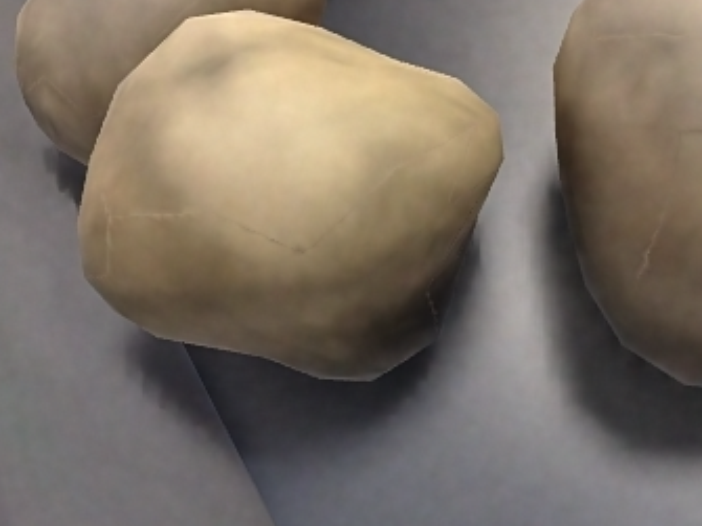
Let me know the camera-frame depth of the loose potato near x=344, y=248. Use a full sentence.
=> The estimated depth of the loose potato near x=344, y=248 from the camera is 42 mm.
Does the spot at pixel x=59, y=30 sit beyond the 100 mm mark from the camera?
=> nope
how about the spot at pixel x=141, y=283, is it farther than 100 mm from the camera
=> nope
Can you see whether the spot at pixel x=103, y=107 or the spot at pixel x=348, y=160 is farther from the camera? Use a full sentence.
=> Comparing how far the spot at pixel x=103, y=107 and the spot at pixel x=348, y=160 are from the camera, the farther is the spot at pixel x=103, y=107.
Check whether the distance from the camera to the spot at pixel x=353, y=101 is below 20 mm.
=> nope
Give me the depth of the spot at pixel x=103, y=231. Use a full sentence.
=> Relative to the camera, the spot at pixel x=103, y=231 sits at a depth of 43 mm.
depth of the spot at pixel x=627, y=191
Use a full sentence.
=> Measured from the camera, the spot at pixel x=627, y=191 is 46 mm away.
